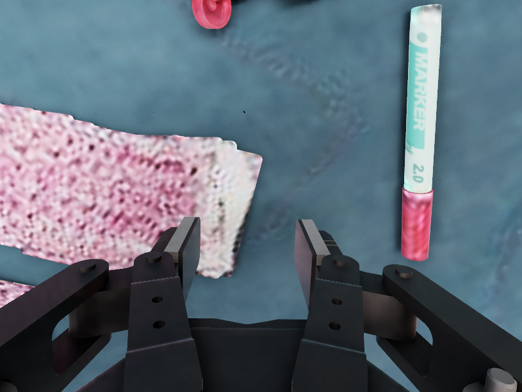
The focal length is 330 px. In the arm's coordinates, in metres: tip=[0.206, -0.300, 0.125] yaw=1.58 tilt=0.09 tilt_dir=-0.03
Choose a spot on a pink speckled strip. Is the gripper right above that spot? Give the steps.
Pink speckled strip: at (79, 161)
Spot straight below the gripper: (249, 192)
Error right in the image ≈ -0.102 m
Error up in the image ≈ 0.017 m
Image right, in the arm's axes = (cos(yaw), sin(yaw)) = (cos(1.58), sin(1.58)) = (-0.009, 1.000)
Image up, in the arm's axes = (-sin(yaw), cos(yaw)) = (-1.000, -0.009)
Move = error right × image right + error up × image up = -0.102 × (-0.009, 1.000) + 0.017 × (-1.000, -0.009) = (-0.016, -0.102) m
New position = tip + move = (0.206, -0.300) + (-0.016, -0.102) = (0.190, -0.402) m
Length of the move = √((-0.016)² + (-0.102)²) = 0.103 m
Lined up (within 0.02 m)? 0.103 ≥ 0.02, so no
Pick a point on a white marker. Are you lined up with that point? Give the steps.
White marker: at (423, 122)
Spot straight below the gripper: (249, 192)
Error right in the image ≈ 0.094 m
Error up in the image ≈ 0.049 m
Image right, in the arm's axes = (cos(yaw), sin(yaw)) = (cos(1.58), sin(1.58)) = (-0.009, 1.000)
Image up, in the arm's axes = (-sin(yaw), cos(yaw)) = (-1.000, -0.009)
Move = error right × image right + error up × image up = 0.094 × (-0.009, 1.000) + 0.049 × (-1.000, -0.009) = (-0.050, 0.094) m
New position = tip + move = (0.206, -0.300) + (-0.050, 0.094) = (0.156, -0.206) m
Length of the move = √((-0.050)² + 0.094²) = 0.106 m
Lined up (within 0.02 m)? 0.106 ≥ 0.02, so no
